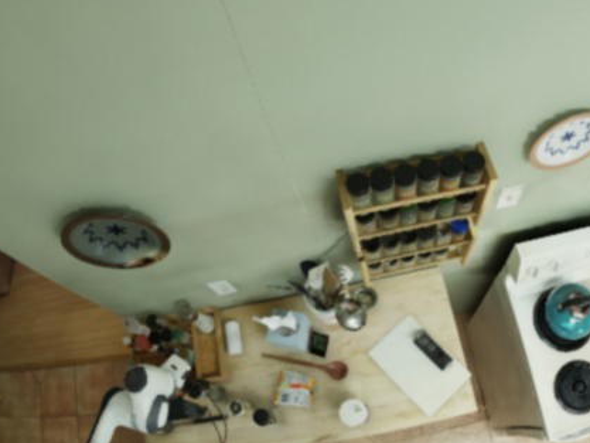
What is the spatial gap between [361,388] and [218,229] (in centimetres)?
72.2

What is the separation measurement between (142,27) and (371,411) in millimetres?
1253

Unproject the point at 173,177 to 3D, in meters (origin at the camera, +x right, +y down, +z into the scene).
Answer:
(-0.246, -0.087, 0.844)

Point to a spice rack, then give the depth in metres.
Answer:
(488, 176), 0.812 metres

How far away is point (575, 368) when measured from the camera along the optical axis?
46.52 inches

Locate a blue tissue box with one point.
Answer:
(282, 338)

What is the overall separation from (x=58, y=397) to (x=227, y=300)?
78.67 inches

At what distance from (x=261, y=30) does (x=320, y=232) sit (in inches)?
25.94

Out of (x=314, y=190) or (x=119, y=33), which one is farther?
(x=314, y=190)

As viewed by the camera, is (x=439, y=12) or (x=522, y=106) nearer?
(x=439, y=12)

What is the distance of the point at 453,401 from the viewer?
124.8cm

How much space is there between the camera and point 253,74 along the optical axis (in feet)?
2.090

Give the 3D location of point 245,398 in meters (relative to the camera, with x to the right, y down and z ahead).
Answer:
(-0.187, 0.607, 1.410)

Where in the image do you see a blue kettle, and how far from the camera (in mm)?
[558, 306], 1180 mm

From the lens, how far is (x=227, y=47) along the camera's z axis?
58.5 centimetres

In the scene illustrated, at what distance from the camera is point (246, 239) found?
1.119m

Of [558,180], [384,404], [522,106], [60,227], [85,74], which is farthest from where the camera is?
[384,404]

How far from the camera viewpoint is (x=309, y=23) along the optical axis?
1.841ft

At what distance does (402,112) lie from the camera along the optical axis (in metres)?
0.747

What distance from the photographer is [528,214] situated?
3.946 ft
